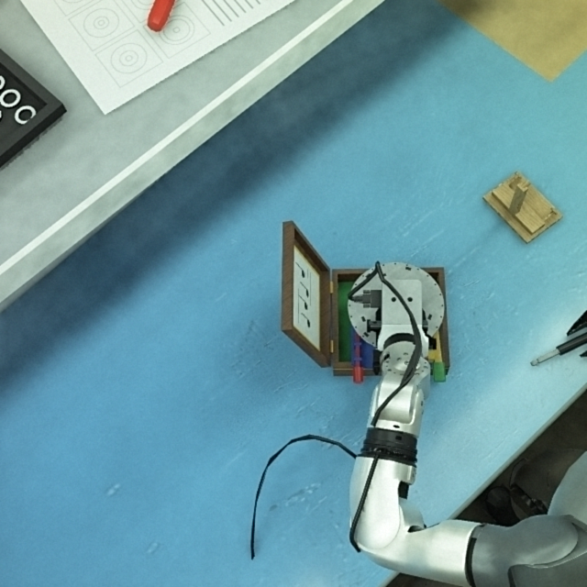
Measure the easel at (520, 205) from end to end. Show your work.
Physical size ≈ 9.8 cm
Endpoints: (500, 184), (545, 231)
Apparent size = sqrt((545 - 500)^2 + (231 - 184)^2) = 65 px
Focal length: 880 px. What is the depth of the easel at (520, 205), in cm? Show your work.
Distance from the camera = focal length * physical size / apparent size = 880 * 9.8 / 65 = 132.7 cm
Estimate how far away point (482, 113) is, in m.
1.411
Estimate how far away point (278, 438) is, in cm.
123.1
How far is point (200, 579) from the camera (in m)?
1.166
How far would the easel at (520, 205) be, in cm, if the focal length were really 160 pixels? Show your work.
Distance from the camera = focal length * physical size / apparent size = 160 * 9.8 / 65 = 24.1 cm
